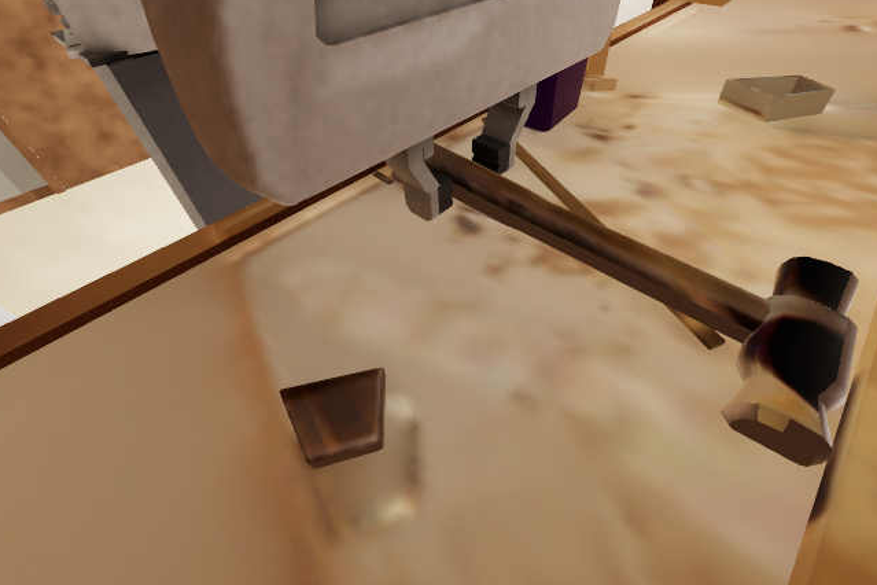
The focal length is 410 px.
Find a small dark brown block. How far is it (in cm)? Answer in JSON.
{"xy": [325, 415], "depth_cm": 18.1}
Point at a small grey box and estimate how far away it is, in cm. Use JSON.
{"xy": [743, 94], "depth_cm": 37.3}
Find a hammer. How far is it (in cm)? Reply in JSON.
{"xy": [781, 350], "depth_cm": 12.2}
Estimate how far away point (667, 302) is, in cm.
14.8
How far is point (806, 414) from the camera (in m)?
0.11
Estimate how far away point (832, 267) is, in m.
0.14
